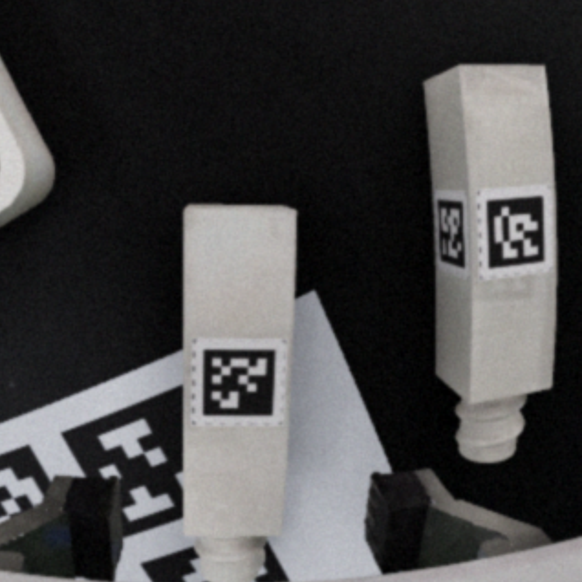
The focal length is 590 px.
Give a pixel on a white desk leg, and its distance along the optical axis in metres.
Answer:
(489, 288), 0.167 metres

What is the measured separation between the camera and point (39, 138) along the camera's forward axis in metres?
0.167

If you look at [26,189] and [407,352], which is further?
[407,352]

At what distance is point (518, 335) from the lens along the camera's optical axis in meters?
0.171

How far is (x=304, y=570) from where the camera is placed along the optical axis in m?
0.212

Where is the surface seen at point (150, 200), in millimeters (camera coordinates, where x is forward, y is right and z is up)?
(179, -44, 28)

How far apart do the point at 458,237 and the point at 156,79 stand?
0.105m

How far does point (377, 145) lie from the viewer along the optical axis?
0.185 metres

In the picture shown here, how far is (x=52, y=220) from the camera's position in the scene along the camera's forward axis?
0.577 ft

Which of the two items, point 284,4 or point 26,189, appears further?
point 284,4

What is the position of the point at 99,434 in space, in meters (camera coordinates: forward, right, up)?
(0.191, -0.064, -0.051)

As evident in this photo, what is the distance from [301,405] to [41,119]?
0.419 ft

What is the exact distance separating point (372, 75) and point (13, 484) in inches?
7.49

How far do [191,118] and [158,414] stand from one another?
9.8 centimetres

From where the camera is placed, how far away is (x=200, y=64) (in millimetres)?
173

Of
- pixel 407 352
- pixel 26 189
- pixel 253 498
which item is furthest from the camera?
pixel 407 352

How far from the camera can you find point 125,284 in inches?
7.20

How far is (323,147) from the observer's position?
0.183m
